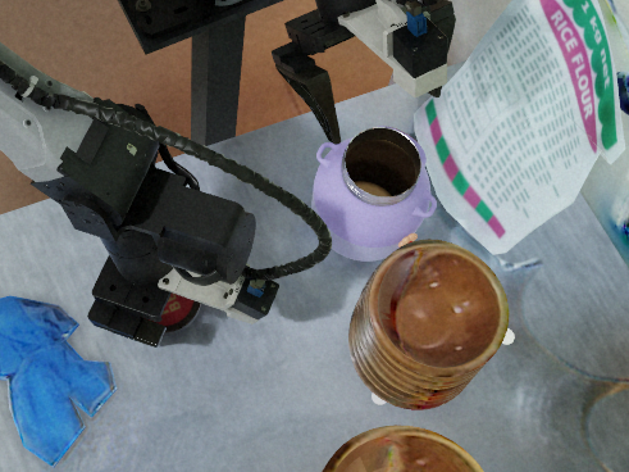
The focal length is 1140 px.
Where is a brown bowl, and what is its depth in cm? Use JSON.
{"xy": [454, 335], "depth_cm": 94.6}
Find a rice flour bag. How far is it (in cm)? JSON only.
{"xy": [542, 122], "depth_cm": 100.3}
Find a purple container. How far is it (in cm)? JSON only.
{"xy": [364, 213], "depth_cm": 100.1}
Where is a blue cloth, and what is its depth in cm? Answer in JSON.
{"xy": [16, 328], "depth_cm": 103.9}
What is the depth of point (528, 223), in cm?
103.6
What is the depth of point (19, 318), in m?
1.043
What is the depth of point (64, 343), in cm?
103.9
